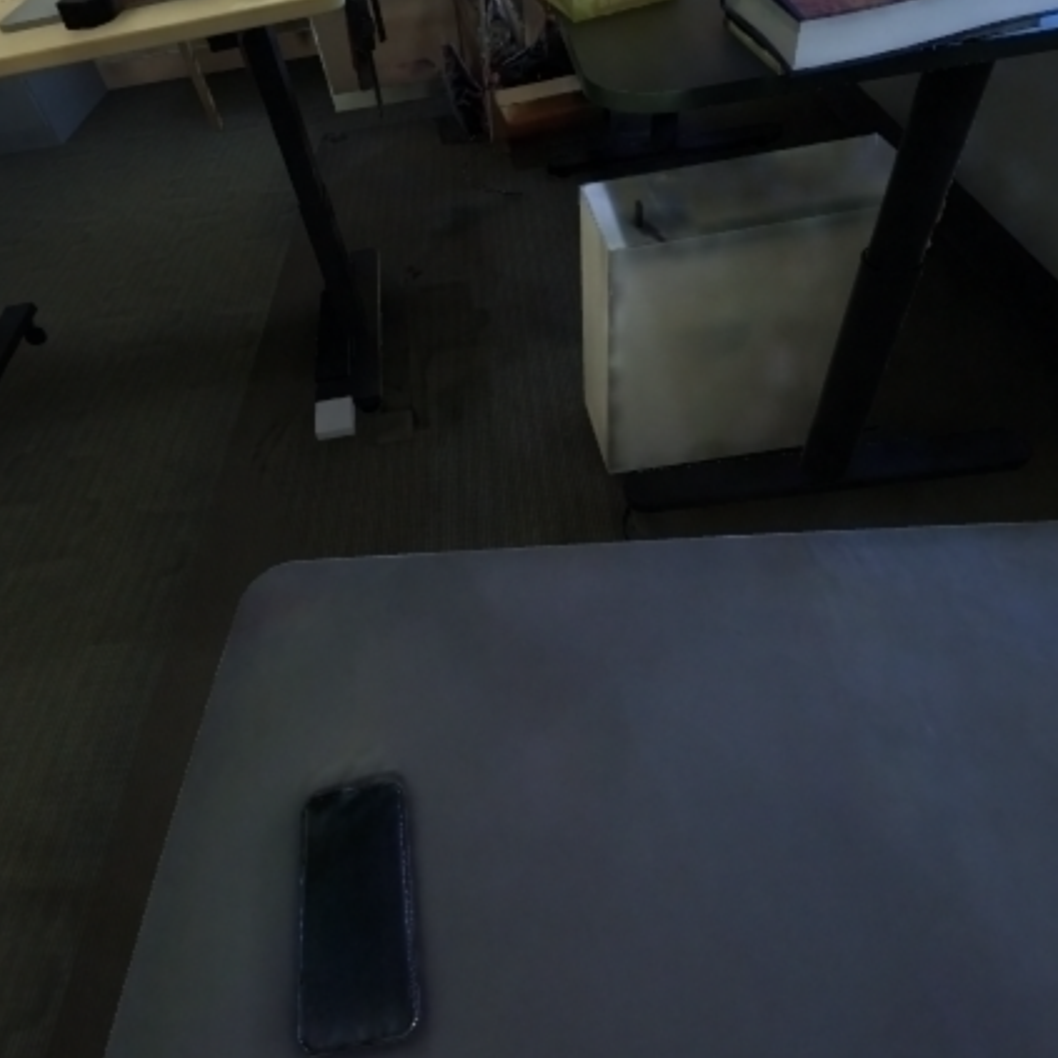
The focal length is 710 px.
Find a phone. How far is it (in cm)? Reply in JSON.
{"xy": [363, 971], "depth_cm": 46.2}
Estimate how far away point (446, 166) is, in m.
2.21
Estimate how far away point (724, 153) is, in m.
2.01
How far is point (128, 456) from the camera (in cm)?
152.0
